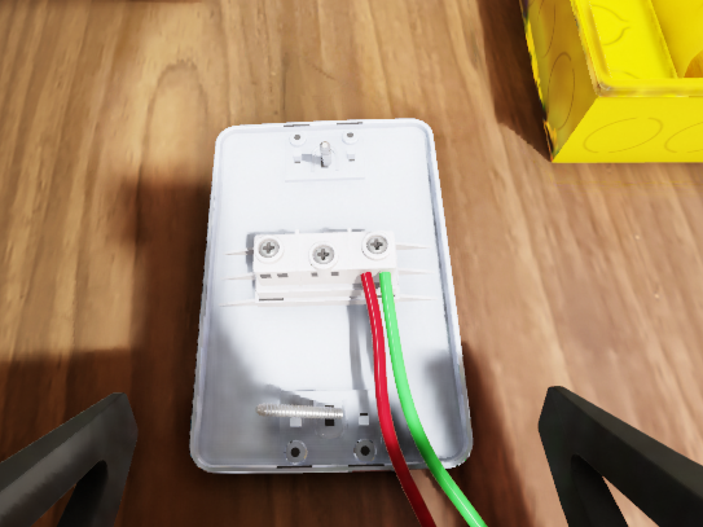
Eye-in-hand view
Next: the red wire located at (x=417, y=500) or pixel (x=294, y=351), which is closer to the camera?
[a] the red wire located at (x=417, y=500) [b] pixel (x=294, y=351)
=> a
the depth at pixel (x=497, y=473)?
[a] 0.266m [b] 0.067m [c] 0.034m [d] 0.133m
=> d
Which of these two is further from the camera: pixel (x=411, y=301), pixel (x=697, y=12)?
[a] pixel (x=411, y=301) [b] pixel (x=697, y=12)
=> b
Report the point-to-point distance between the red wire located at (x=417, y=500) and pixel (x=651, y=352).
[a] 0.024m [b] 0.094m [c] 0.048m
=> b
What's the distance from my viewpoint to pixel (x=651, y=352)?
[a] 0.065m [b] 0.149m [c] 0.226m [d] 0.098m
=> b
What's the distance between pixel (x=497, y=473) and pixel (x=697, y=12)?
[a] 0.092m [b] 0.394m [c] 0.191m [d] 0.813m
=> c
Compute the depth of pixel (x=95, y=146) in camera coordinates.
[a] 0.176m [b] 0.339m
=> a
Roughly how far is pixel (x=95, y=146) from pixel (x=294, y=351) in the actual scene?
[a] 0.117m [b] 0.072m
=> a
